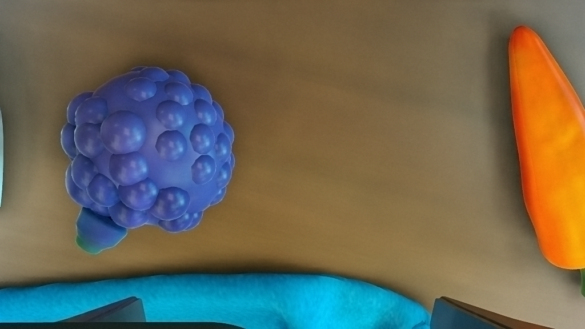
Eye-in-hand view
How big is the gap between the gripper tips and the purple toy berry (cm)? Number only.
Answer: 7
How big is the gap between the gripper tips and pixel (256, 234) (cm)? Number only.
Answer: 10
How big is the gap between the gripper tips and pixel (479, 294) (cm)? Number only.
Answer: 14
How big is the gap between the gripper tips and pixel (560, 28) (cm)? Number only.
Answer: 14
